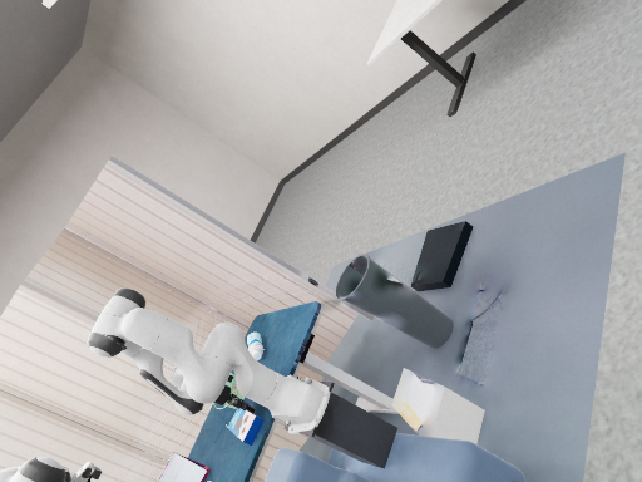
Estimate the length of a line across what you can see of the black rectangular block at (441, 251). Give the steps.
Real size ≈ 39.5 cm
Opposite edges: (427, 289), (452, 224)
Size in the image = sqrt((452 - 427)^2 + (289 - 224)^2) = 70 px
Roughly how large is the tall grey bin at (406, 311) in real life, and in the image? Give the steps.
Real size ≈ 59.0 cm
Opposite edges: (343, 271), (452, 329)
Size in the image = sqrt((452 - 343)^2 + (329 - 271)^2) = 123 px
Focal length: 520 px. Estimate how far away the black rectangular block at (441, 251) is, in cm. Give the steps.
Distance from the camera = focal length * real size / size in the image = 520 * 39.5 / 70 = 293.4 cm
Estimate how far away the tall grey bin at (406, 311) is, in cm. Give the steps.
Distance from the camera = focal length * real size / size in the image = 520 * 59.0 / 123 = 249.4 cm
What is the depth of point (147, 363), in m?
1.69
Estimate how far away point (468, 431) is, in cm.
200.4
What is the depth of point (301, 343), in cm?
200.3
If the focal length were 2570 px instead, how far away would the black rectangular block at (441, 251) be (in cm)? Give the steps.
Distance from the camera = focal length * real size / size in the image = 2570 * 39.5 / 70 = 1450.2 cm
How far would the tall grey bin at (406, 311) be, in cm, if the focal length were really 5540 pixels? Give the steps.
Distance from the camera = focal length * real size / size in the image = 5540 * 59.0 / 123 = 2657.4 cm
